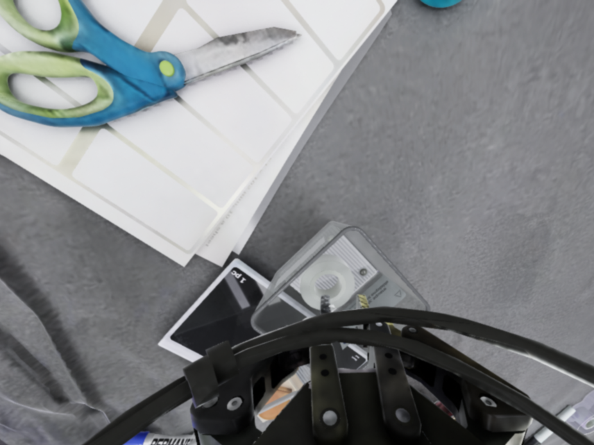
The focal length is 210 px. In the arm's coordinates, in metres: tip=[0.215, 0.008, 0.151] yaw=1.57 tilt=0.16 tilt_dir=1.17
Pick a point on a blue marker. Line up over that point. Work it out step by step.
Blue marker: at (183, 441)
Going straight down, the gripper lands at: (332, 278)
Offset right in the image ≈ -0.182 m
Offset up in the image ≈ -0.202 m
Image right, in the arm's axes = (cos(yaw), sin(yaw)) = (cos(1.57), sin(1.57)) = (0.001, 1.000)
Image up, in the arm's axes = (-sin(yaw), cos(yaw)) = (-1.000, 0.001)
Move = offset right × image right + offset up × image up = -0.182 × (0.001, 1.000) + (-0.202) × (-1.000, 0.001) = (0.202, -0.182) m
New position = tip + move = (0.215, 0.008) + (0.202, -0.182) = (0.417, -0.174) m
Distance to move = √(0.202² + (-0.182)²) = 0.272 m
Lined up already (within 0.02 m)? 0.272 ≥ 0.02, so no
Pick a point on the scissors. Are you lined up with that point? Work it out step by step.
Scissors: at (127, 78)
Going straight down, the gripper lands at: (332, 278)
Offset right in the image ≈ -0.143 m
Offset up in the image ≈ 0.165 m
Image right, in the arm's axes = (cos(yaw), sin(yaw)) = (cos(1.57), sin(1.57)) = (0.001, 1.000)
Image up, in the arm's axes = (-sin(yaw), cos(yaw)) = (-1.000, 0.001)
Move = offset right × image right + offset up × image up = -0.143 × (0.001, 1.000) + 0.165 × (-1.000, 0.001) = (-0.165, -0.143) m
New position = tip + move = (0.215, 0.008) + (-0.165, -0.143) = (0.050, -0.135) m
Distance to move = √((-0.165)² + (-0.143)²) = 0.218 m
Lined up (within 0.02 m)? 0.218 ≥ 0.02, so no
